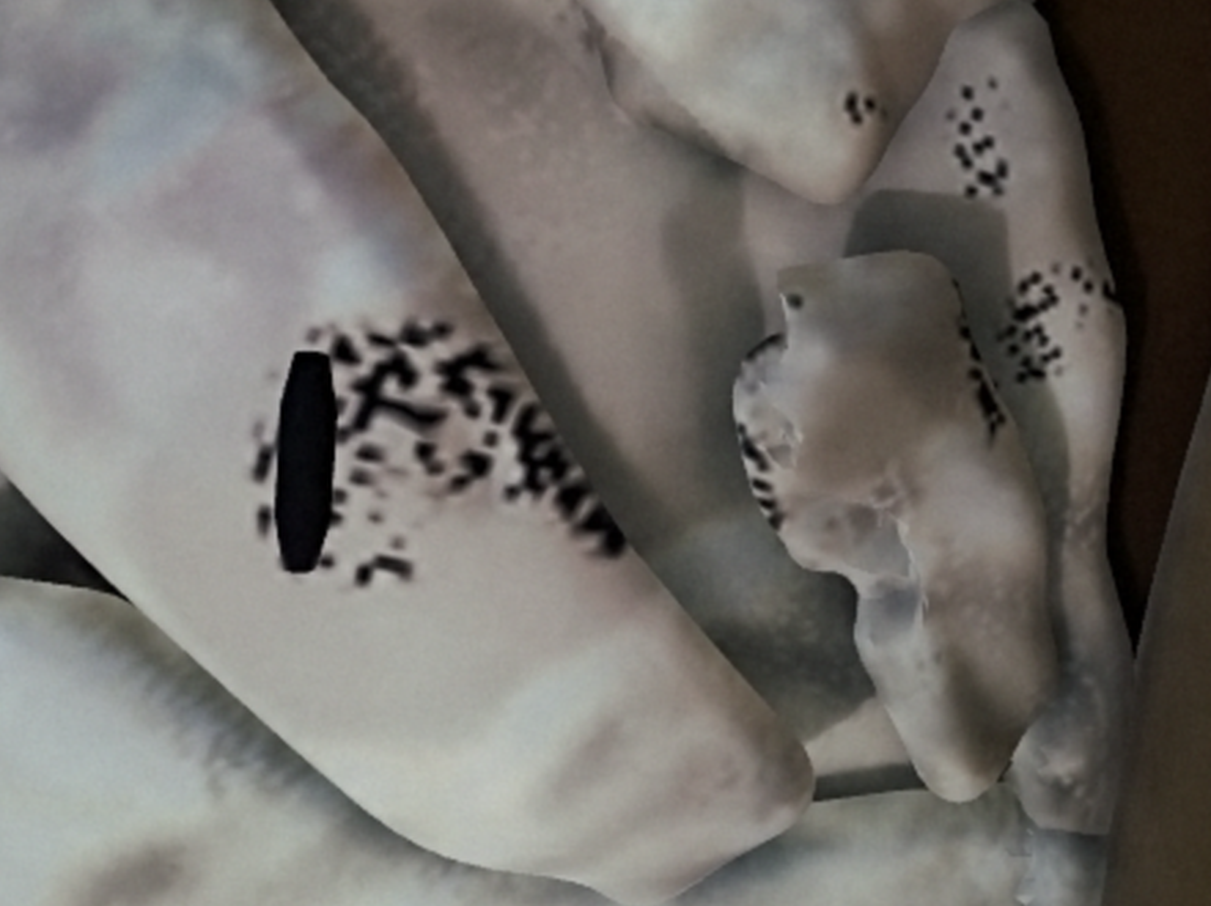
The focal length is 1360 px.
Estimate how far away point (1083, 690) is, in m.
0.175
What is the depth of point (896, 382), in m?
0.135
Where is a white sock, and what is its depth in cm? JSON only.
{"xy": [267, 240], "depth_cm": 10.8}
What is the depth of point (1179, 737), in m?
0.156
